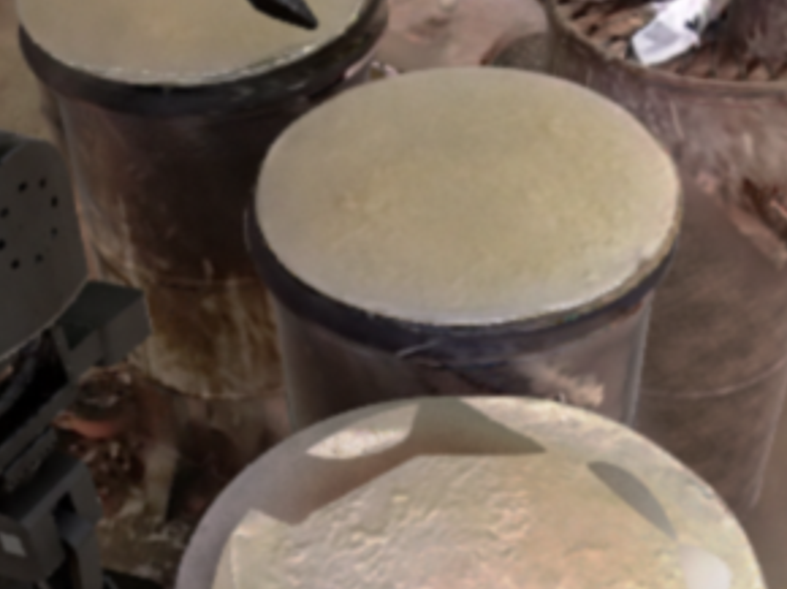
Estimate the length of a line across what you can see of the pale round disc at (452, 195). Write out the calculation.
True span ≈ 39.0 cm
Opposite edges: (255, 195), (677, 195)
Span in pixels = 677 - 255 = 422 px
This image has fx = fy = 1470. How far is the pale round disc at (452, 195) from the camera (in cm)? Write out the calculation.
Depth = focal length · true span / span in pixels = 1470 · 39.0 / 422 = 135.9 cm
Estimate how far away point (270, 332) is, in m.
1.804
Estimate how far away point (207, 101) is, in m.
1.550
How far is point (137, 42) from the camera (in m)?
1.546
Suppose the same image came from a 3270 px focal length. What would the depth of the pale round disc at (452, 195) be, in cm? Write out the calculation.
Depth = focal length · true span / span in pixels = 3270 · 39.0 / 422 = 302.2 cm
